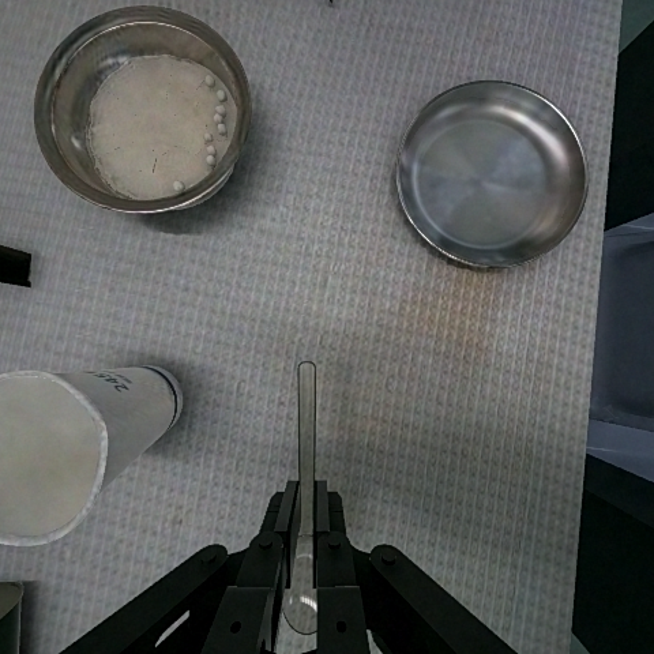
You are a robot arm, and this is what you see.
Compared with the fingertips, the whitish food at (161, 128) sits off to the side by one hundred four millimetres to the left.
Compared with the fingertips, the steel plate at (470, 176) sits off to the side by one hundred twenty-three millimetres to the right.
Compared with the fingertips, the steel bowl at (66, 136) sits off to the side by one hundred sixty millimetres to the left.
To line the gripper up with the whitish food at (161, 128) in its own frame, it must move two hundred thirty millimetres up.
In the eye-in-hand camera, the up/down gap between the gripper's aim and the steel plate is two hundred nine millimetres up.
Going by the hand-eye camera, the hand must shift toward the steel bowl up.
